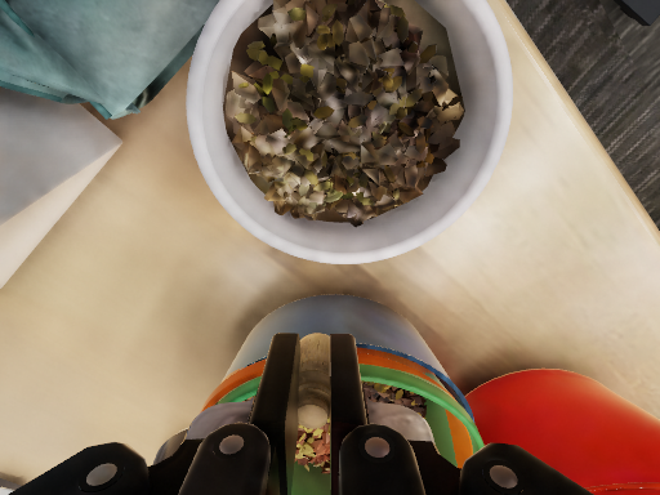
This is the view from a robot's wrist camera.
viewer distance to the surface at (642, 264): 19 cm
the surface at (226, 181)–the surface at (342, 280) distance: 9 cm
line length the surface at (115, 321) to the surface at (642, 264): 26 cm
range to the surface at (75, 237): 18 cm
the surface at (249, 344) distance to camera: 18 cm
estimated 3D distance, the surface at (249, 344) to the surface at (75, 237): 9 cm
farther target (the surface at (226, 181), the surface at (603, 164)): the surface at (603, 164)
